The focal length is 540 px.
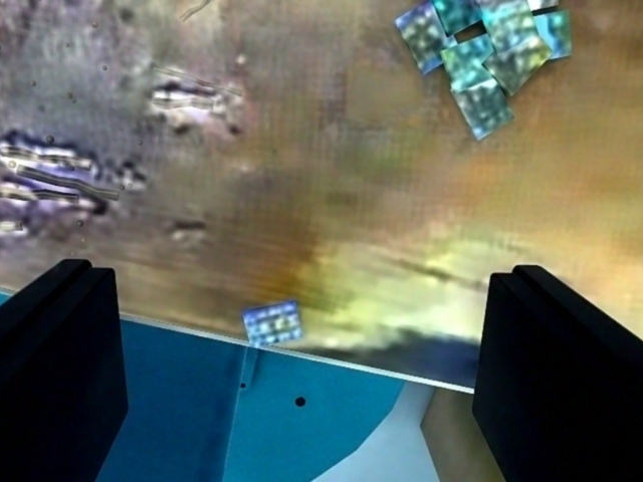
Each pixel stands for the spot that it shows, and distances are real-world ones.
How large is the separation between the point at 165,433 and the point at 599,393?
10.65 inches

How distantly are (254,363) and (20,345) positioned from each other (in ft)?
1.961

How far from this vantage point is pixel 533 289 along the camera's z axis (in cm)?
6.6

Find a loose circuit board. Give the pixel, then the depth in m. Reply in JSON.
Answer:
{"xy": [488, 105], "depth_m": 0.092}

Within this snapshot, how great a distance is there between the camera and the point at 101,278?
65 mm

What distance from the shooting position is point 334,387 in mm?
657

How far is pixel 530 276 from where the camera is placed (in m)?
0.068

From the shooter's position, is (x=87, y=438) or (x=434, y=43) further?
(x=434, y=43)

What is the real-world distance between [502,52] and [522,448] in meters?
0.060

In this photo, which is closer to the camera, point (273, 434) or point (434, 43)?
point (434, 43)

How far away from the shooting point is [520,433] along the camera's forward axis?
0.203 ft

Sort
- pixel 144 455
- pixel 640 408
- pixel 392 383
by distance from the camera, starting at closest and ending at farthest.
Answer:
pixel 640 408 → pixel 144 455 → pixel 392 383

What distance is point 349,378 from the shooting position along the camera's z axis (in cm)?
65.5

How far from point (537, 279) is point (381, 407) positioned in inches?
24.97

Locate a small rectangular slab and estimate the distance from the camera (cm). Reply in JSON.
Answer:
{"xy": [277, 324], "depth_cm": 10.0}

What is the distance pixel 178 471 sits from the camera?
0.837 ft

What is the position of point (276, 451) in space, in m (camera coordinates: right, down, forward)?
(-0.056, 0.265, 0.675)

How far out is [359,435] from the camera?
675mm

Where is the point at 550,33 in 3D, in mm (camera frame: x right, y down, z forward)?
(38, -34, 90)
